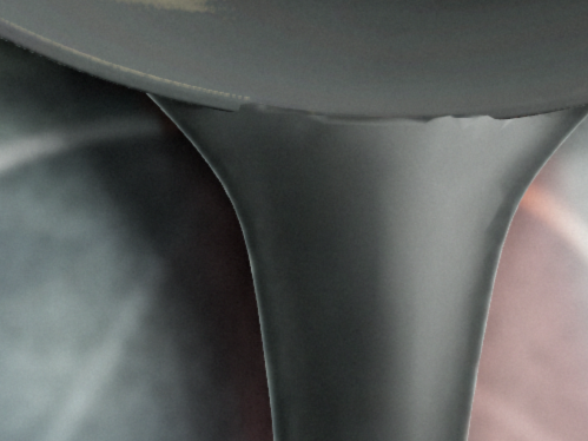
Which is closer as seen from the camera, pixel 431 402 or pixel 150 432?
pixel 431 402

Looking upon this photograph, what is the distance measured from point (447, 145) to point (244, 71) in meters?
0.020

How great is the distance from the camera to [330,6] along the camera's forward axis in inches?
5.07

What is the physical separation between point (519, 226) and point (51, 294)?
4.9 centimetres

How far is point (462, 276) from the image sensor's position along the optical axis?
0.368 feet

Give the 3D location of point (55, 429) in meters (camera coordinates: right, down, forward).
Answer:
(-0.024, 0.022, 0.136)

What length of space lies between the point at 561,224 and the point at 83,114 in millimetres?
51

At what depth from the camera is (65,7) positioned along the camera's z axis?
0.398ft

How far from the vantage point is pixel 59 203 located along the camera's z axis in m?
0.136

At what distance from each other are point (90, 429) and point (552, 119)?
0.190ft

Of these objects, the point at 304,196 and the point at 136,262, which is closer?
the point at 304,196

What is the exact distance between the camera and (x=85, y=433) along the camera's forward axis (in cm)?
13.6

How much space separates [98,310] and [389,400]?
0.038 metres

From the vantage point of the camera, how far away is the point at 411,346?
0.111 m

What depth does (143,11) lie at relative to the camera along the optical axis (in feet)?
0.409

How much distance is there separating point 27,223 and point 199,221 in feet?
0.058

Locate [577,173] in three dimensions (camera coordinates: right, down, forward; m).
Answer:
(0.030, -0.005, 0.134)

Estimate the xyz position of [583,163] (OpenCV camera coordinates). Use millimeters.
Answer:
(30, -6, 134)

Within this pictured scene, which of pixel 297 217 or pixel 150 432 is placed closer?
pixel 297 217

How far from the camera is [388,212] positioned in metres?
0.111

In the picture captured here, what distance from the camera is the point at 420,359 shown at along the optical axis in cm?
11.1
